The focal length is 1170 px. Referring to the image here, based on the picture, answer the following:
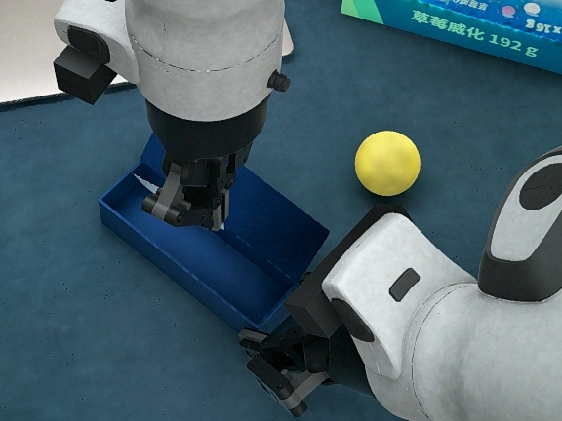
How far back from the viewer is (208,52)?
2.007ft

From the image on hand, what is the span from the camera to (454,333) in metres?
0.639

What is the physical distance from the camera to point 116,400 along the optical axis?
834 millimetres

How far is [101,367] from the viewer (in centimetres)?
84.7

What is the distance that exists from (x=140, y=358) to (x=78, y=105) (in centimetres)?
23.9

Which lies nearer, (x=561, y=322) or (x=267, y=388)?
(x=561, y=322)

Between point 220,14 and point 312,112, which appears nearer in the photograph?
point 220,14

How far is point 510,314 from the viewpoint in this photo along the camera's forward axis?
613 mm

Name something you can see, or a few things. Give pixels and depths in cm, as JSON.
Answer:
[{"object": "yellow ball", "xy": [394, 174], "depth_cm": 90.0}]

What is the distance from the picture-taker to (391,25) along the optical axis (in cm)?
103.2

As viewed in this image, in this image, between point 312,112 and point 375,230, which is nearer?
point 375,230

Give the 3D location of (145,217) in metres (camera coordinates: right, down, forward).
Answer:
(-0.106, 0.006, 0.914)

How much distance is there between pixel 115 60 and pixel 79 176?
285mm

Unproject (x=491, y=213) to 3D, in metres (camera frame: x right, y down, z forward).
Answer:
(0.167, 0.003, 0.934)

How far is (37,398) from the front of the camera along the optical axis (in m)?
0.832

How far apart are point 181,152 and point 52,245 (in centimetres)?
23.9

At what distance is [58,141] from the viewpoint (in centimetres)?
95.2

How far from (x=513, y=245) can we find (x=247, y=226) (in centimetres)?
28.4
